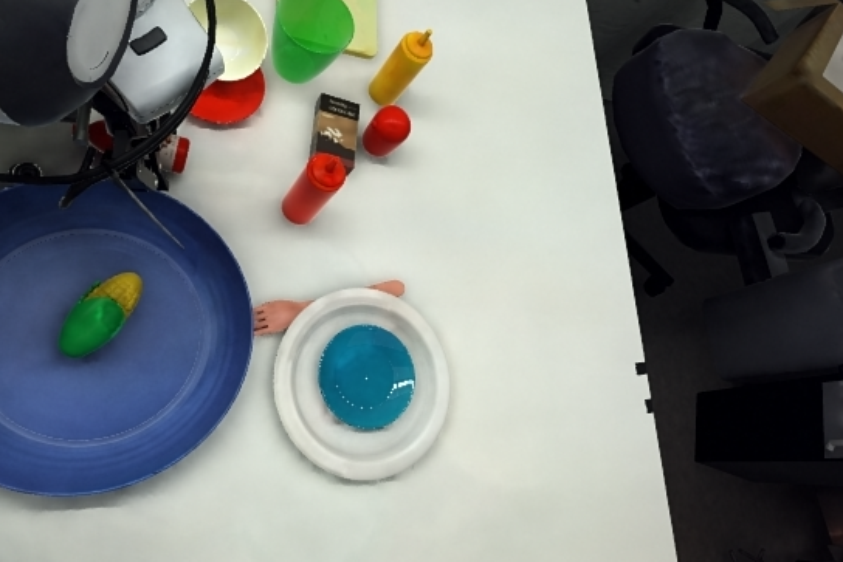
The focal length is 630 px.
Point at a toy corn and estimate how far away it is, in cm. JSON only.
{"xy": [110, 304], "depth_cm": 48.0}
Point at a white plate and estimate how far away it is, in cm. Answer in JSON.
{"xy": [292, 400], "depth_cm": 54.9}
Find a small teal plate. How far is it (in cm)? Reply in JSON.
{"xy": [378, 361], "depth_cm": 60.7}
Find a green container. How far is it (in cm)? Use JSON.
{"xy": [315, 23], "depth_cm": 64.4}
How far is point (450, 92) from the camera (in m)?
0.743
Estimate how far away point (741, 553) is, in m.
1.733
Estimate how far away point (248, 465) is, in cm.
53.7
